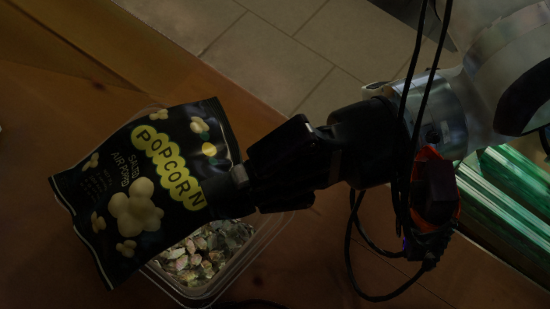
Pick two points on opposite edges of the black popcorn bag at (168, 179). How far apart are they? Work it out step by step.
Actual size ~ 16.0 cm
Opposite edges: (74, 230), (237, 142)
Size in pixels = sqrt((237 - 74)**2 + (230 - 142)**2) = 185 px
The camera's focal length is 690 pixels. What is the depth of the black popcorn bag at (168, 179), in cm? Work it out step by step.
Distance = focal length * actual size / size in pixels = 690 * 16.0 / 185 = 59.7 cm
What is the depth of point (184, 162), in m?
0.595
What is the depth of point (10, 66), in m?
0.795
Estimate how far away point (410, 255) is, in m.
0.637
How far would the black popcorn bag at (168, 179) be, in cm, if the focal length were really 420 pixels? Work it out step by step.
Distance = focal length * actual size / size in pixels = 420 * 16.0 / 185 = 36.3 cm
